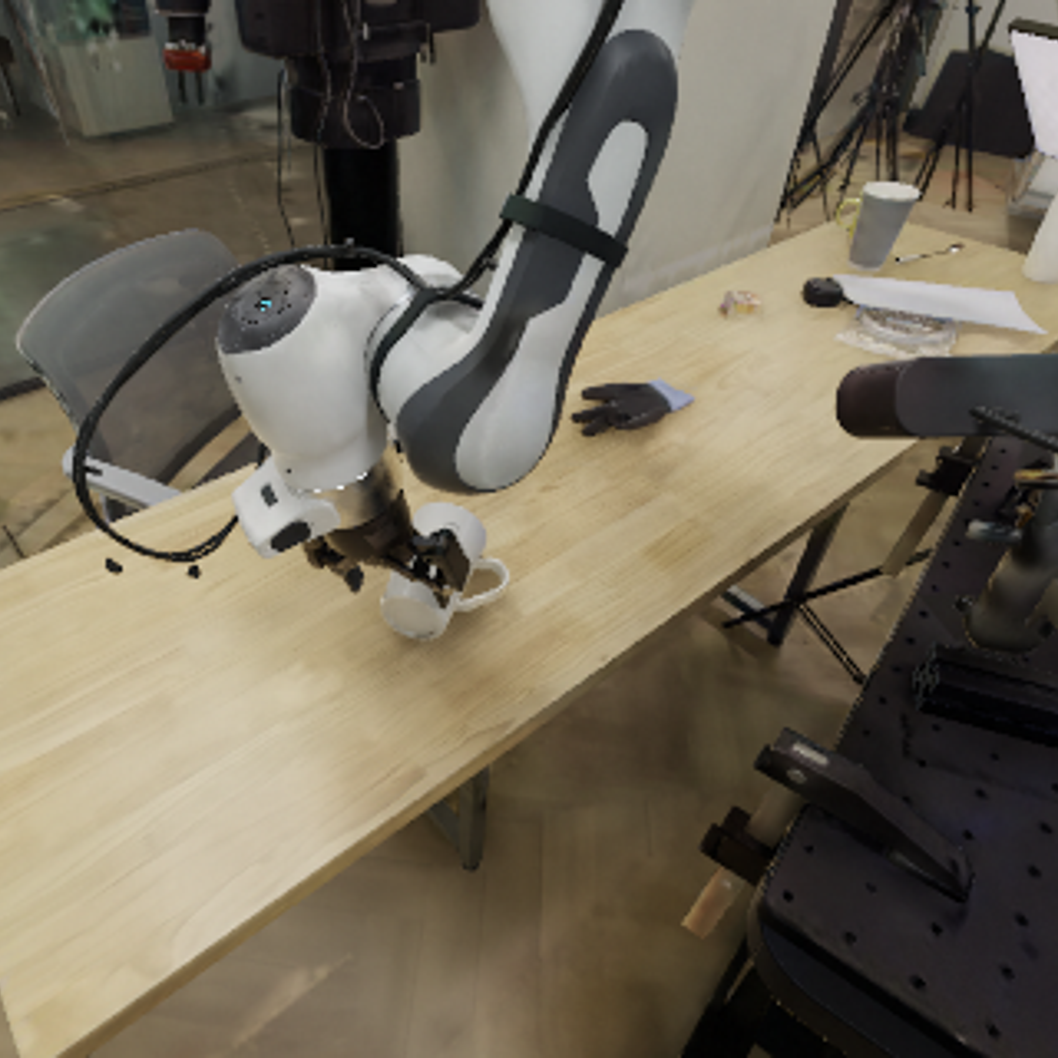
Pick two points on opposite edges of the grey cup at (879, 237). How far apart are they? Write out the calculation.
True span ≈ 15.7 cm
Endpoints: (872, 270), (893, 182)
Span in the image = sqrt((893 - 872)^2 + (270 - 182)^2) = 90 px
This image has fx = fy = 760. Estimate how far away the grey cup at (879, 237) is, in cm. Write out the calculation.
Depth = focal length * true span / span in the image = 760 * 15.7 / 90 = 132.6 cm
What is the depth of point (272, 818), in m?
0.629
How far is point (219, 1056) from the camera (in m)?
1.079
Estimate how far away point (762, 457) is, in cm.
99.1
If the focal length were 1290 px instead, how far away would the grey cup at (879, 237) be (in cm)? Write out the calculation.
Depth = focal length * true span / span in the image = 1290 * 15.7 / 90 = 225.0 cm
